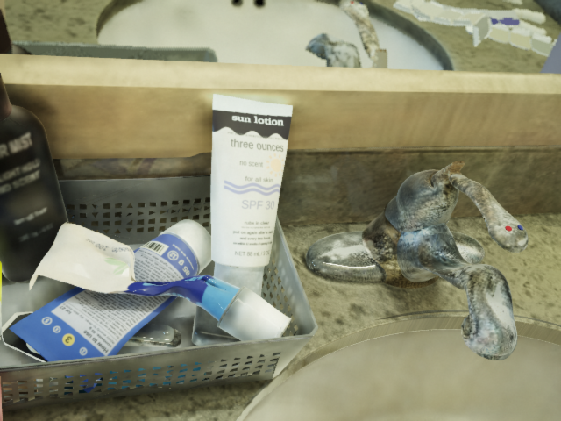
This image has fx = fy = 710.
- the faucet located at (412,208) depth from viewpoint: 52.4 centimetres
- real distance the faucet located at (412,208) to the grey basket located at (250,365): 17.1 centimetres
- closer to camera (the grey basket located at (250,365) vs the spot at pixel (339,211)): the grey basket located at (250,365)
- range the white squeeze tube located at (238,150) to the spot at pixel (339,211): 14.3 centimetres
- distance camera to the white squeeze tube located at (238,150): 48.2 centimetres
